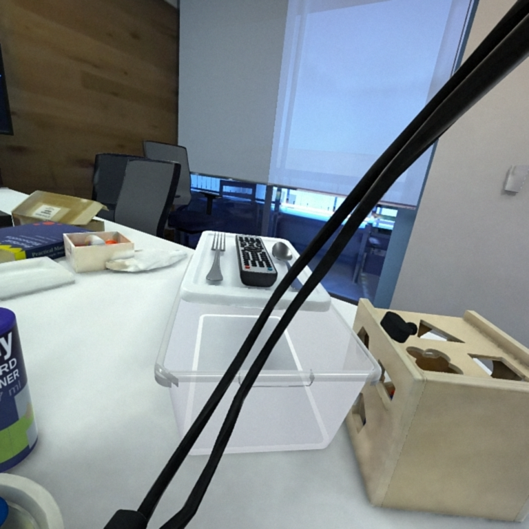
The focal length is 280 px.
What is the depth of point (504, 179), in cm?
127.5
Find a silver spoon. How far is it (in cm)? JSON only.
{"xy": [281, 251], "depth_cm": 52.8}
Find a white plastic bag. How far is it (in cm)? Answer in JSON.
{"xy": [133, 264], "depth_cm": 68.1}
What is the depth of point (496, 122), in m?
1.247
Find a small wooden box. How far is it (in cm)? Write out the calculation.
Position in the image: (112, 252)
Endpoints: (65, 253), (134, 249)
Size in pixels = √((134 − 65)² + (253 − 249)²) = 69 px
Actual size ≈ 16.5 cm
Distance from the camera = focal length × actual size / size in pixels = 280 × 16.5 / 69 = 67.0 cm
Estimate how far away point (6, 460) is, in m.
0.243
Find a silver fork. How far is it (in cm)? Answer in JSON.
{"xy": [211, 275], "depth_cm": 38.4}
